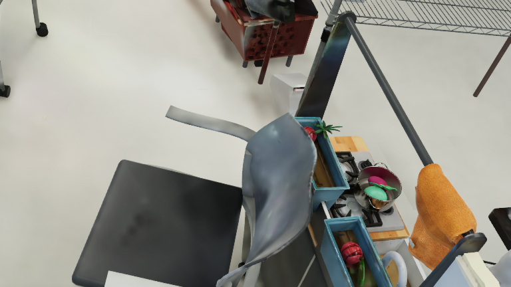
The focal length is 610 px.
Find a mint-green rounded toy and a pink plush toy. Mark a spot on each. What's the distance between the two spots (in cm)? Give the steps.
Mint-green rounded toy: at (382, 194), depth: about 168.7 cm
Pink plush toy: at (378, 184), depth: about 171.9 cm
Difference across the image: about 2.6 cm
Depth difference = 171.9 - 168.7 = 3.2 cm
Total distance = sqrt(difference across the image^2 + depth difference^2) = sqrt(2.6^2 + 3.2^2) = 4.1 cm
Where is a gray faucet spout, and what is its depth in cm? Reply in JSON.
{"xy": [403, 284], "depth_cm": 137.4}
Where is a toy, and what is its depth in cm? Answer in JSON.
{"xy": [355, 254], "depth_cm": 144.1}
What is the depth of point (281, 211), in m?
1.554
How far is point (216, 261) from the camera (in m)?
1.685
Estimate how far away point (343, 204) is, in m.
1.715
